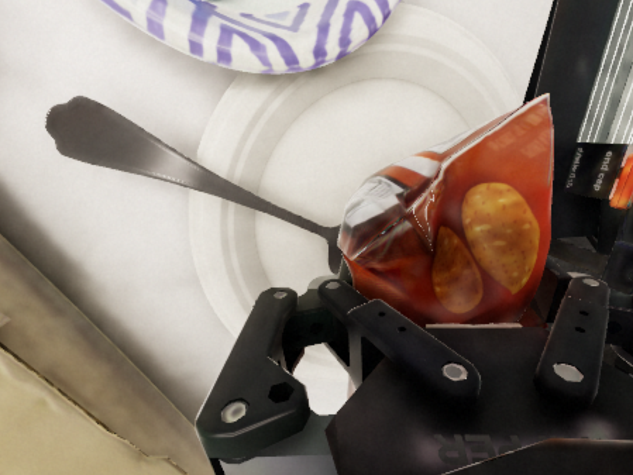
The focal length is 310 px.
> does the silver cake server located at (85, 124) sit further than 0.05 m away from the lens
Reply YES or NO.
YES
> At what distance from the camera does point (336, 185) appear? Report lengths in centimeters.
18.6 cm
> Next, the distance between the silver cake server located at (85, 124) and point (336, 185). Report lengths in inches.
4.3 in
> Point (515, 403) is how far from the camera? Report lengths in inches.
2.3 in
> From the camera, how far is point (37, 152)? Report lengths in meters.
0.155 m
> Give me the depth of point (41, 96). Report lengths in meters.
0.150 m
